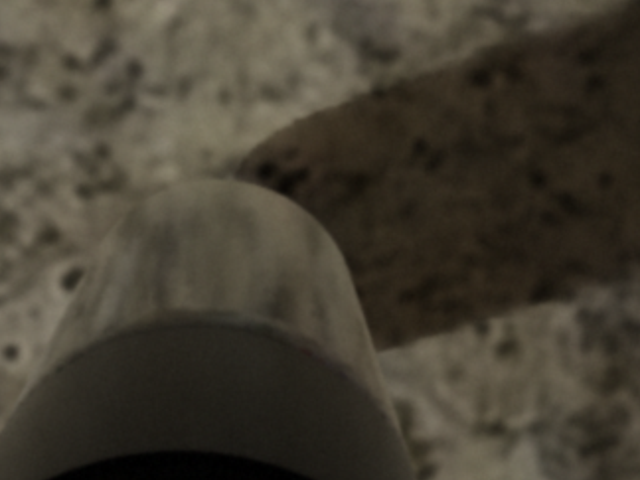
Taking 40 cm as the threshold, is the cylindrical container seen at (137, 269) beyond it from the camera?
Nope.

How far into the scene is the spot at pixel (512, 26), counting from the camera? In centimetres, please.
34.5 cm.

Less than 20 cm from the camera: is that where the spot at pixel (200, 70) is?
Nope.

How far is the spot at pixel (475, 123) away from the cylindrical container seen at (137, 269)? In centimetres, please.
13.8 cm.

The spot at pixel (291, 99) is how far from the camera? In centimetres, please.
34.5 cm.

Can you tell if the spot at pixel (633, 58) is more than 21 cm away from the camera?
Yep.

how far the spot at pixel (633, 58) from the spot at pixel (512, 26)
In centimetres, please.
2.6 cm.

